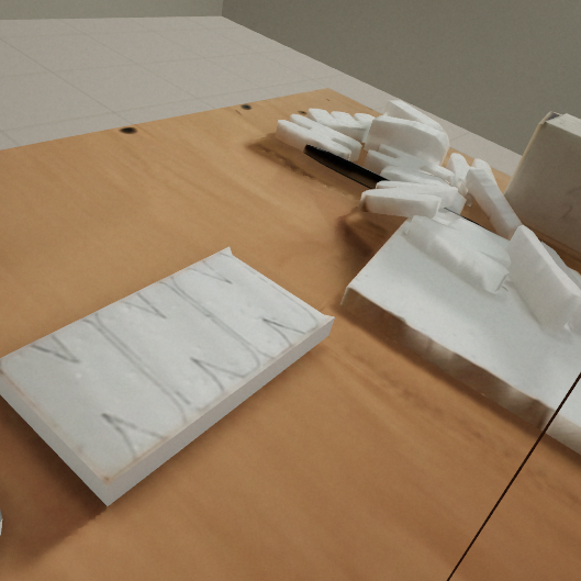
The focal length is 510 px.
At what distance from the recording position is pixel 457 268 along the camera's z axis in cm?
28.0

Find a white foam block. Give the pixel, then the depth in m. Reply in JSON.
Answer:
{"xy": [218, 336], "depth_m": 0.208}

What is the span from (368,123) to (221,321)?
28.4cm

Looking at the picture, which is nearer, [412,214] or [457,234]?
[457,234]

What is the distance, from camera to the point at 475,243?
286 mm

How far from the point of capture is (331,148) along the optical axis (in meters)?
0.376

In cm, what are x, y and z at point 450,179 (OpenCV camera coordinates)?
(12.3, -8.5, 38.6)

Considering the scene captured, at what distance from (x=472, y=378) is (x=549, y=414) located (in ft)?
0.110

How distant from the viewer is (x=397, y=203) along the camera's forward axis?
318mm

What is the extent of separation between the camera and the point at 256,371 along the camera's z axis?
7.80 inches

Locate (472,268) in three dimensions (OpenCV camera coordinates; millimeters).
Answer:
(98, -12, 273)

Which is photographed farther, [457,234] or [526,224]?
[526,224]

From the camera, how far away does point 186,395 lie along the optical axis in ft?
0.601

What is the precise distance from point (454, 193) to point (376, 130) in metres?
0.111

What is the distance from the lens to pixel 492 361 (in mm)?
231

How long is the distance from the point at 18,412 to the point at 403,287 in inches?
6.96

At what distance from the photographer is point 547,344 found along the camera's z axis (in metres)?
0.249
